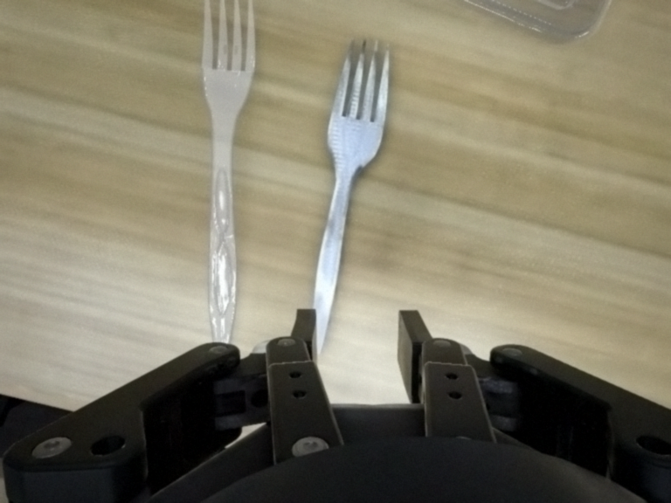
[request] distance from camera to the clear plastic fork seen at column 226, row 100?
a: 11.1 centimetres
b: 21.0 centimetres
c: 3.1 centimetres
d: 5.8 centimetres
[reply] b
[request] Measure how much further back pixel column 594, row 85 is relative to pixel column 534, row 382.
a: 10.3 centimetres
b: 4.3 centimetres
c: 15.9 centimetres
d: 6.7 centimetres
[reply] a
[request] how far away is pixel column 388, row 398 from the camera in this shot
a: 12.2 centimetres
b: 6.2 centimetres
c: 3.1 centimetres
d: 24.1 centimetres
[reply] d
[request] Does the camera see pixel column 284, row 348 from a shorter distance than pixel column 656, row 278?
a: No
b: Yes
[reply] b
[request] Camera distance of pixel column 100, row 318?
a: 23.6 centimetres
b: 45.1 centimetres
c: 12.3 centimetres
[reply] a
[request] Let me know the depth of pixel column 363, row 203.
a: 47.7 centimetres
b: 22.5 centimetres
[reply] b
[request] Please determine how far apart the clear plastic fork seen at column 226, row 100 and pixel column 656, row 278 are.
a: 152.4 centimetres
b: 82.2 centimetres
c: 23.9 centimetres
d: 44.4 centimetres
[reply] c
